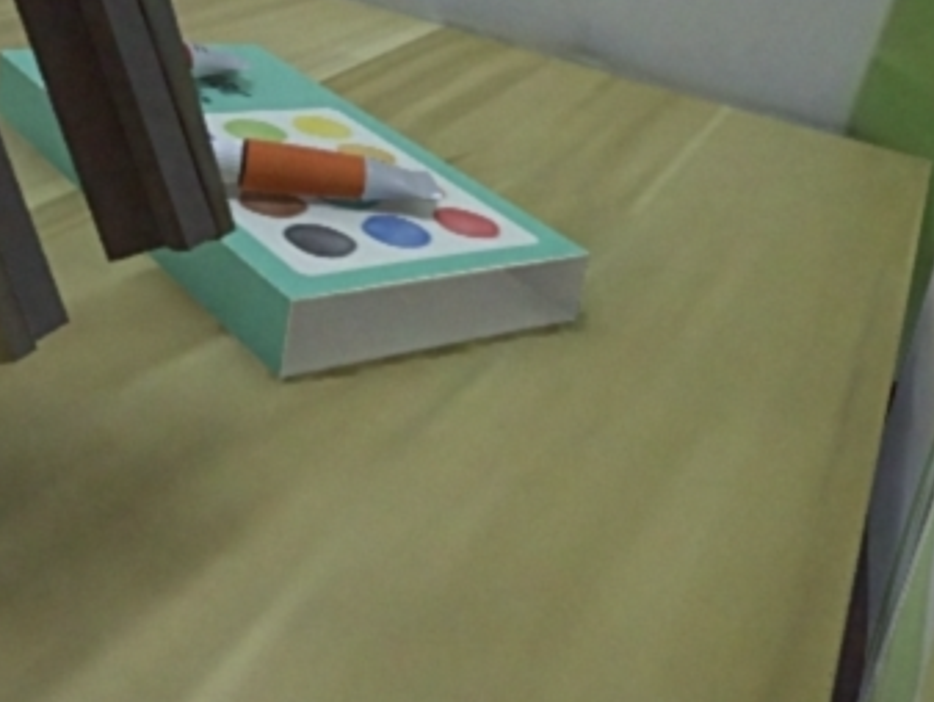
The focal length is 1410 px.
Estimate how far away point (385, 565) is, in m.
0.264
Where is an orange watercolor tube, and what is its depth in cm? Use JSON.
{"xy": [277, 167], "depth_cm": 36.1}
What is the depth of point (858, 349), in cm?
39.6
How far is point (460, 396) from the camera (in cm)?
33.0
